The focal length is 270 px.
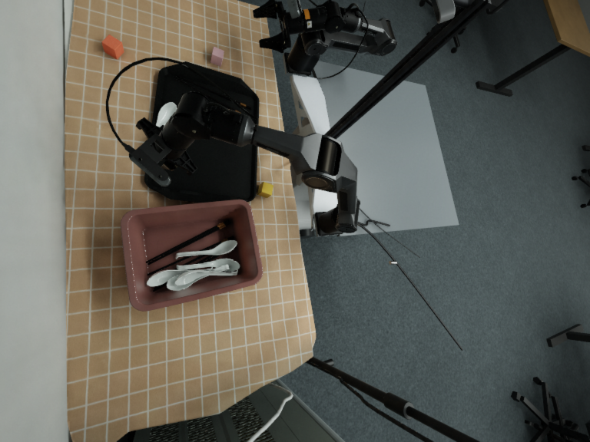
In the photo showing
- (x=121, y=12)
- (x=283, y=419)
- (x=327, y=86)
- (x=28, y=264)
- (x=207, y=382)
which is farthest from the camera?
(x=327, y=86)

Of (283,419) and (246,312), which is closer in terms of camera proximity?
(246,312)

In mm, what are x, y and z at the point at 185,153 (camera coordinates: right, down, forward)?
(-248, -152, 613)

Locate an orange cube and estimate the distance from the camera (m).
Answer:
(117, 47), 0.725 m

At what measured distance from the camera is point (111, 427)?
0.585m

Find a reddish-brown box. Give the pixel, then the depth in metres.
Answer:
(157, 227), 0.701 metres

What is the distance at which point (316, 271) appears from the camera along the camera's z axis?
1.709m

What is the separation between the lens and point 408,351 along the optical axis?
1.870 m

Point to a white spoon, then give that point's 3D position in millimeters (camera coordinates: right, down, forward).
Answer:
(223, 249), at (-196, 79, 748)

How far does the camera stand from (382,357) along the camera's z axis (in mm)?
1773

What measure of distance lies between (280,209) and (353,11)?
0.641m

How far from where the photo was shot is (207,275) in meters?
0.712

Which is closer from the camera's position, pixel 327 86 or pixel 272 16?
pixel 272 16

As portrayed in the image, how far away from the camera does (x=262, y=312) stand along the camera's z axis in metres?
0.770

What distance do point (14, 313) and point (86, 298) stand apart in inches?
8.88

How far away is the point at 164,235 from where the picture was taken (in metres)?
0.705

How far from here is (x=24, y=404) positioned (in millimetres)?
408

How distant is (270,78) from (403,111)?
24.56 inches

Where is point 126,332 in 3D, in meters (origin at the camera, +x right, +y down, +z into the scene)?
(-0.394, 0.261, 0.632)

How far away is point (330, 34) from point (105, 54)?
674 mm
